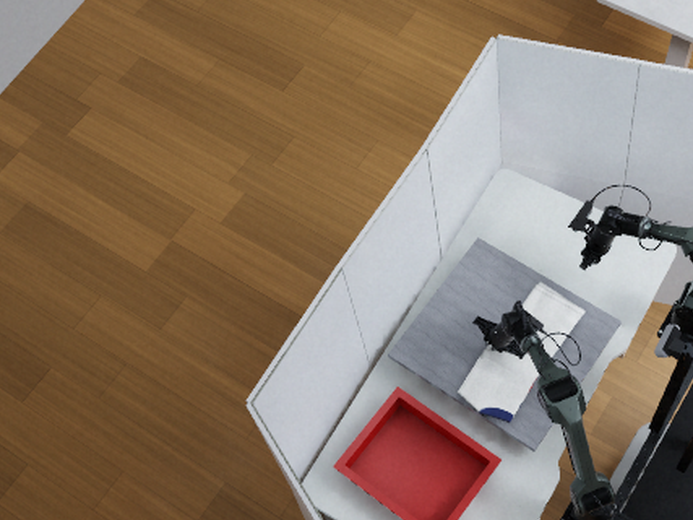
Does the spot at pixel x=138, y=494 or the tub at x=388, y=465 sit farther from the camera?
It's the spot at pixel x=138, y=494.
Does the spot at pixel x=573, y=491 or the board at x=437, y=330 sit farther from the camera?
It's the board at x=437, y=330.
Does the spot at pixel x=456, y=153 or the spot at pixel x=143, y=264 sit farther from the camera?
It's the spot at pixel x=143, y=264.
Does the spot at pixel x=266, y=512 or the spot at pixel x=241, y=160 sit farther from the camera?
It's the spot at pixel x=241, y=160.
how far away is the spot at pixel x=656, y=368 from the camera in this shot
3.85 m, roughly.
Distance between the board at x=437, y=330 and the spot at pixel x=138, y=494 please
1.33 m or so.
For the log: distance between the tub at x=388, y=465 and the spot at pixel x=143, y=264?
Around 1.61 m, point to point.
